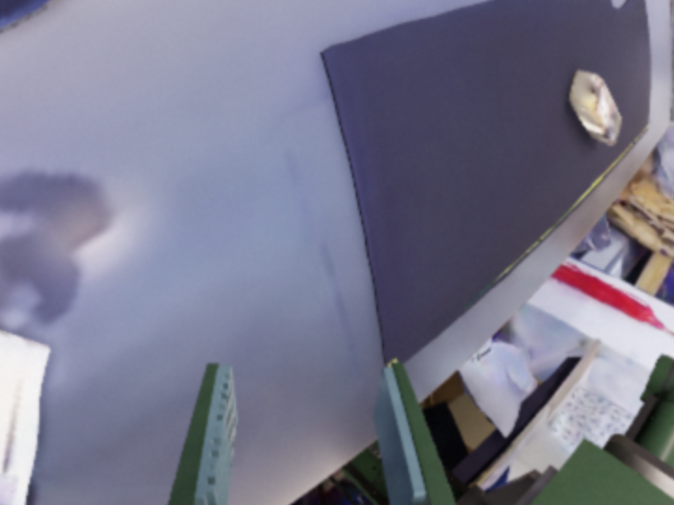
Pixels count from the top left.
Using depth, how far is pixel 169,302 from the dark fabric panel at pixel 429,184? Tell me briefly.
Approximately 226 millimeters.
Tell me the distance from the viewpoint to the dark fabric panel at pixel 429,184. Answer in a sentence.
That's 356 millimeters.
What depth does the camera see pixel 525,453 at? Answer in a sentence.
It's about 1234 millimeters away.
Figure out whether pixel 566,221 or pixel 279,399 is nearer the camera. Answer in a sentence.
Pixel 279,399 sits closer.
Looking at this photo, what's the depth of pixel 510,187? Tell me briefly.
Maybe 442 millimeters.
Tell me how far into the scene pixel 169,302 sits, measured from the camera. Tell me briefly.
Roughly 251 millimeters.
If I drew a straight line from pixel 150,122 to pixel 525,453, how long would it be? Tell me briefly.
Looks like 1448 millimeters.
